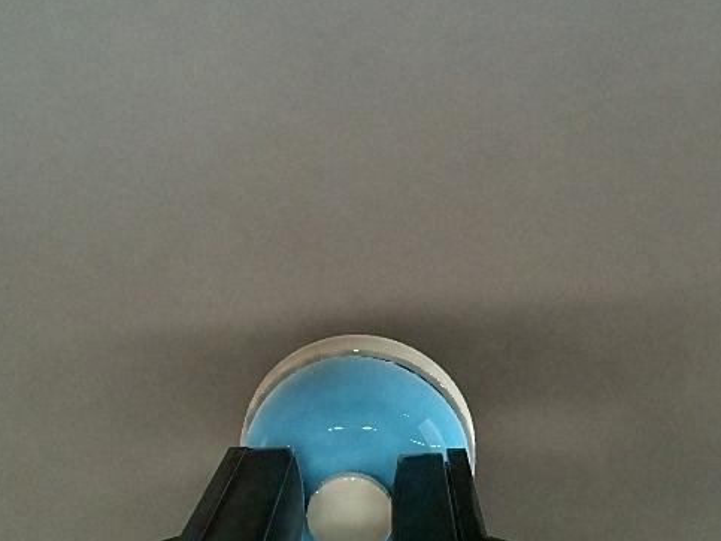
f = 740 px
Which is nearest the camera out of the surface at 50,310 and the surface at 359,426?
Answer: the surface at 359,426
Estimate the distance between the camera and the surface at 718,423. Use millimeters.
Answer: ~245 mm
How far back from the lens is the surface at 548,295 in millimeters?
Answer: ~240 mm
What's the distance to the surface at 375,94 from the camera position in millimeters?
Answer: ~233 mm
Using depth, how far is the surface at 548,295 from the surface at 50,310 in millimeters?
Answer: ~165 mm
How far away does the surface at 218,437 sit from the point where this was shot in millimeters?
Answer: ~252 mm
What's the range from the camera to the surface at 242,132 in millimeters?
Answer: ~236 mm
